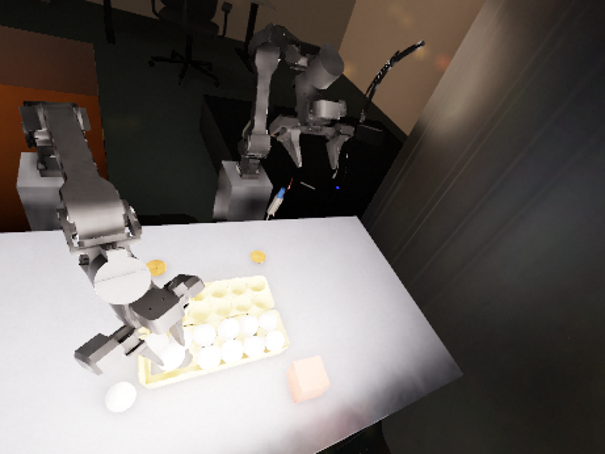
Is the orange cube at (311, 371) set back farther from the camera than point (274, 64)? Nope
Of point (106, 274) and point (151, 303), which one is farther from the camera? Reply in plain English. Comparing point (151, 303) with point (106, 274), the object at greater depth is point (151, 303).
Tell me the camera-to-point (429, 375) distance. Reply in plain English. Point (429, 375) has a depth from the camera of 73.3 cm.
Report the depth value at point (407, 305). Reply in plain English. Seen from the camera, point (407, 305) lies at a depth of 88.3 cm.
